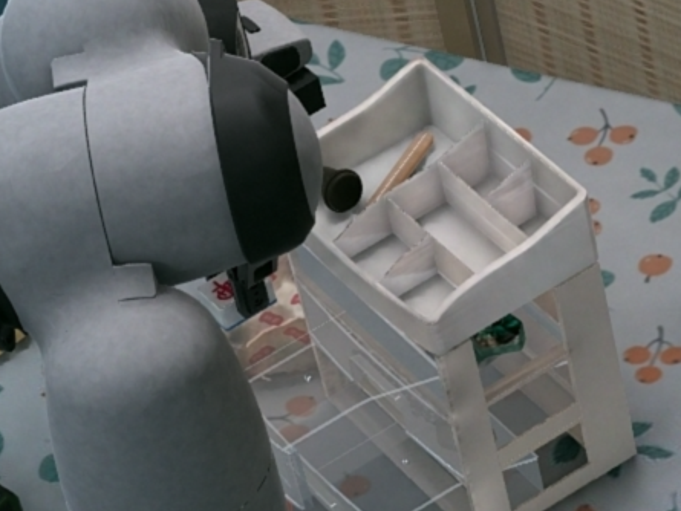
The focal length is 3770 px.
Input: For this image, is pixel <357, 282> less than 6m away from the camera?
Output: yep
Input: depth of pixel <204, 202>
Output: about 1.89m
Input: Find the depth of the black tapered cylinder near <346, 184>.
Output: about 2.61m
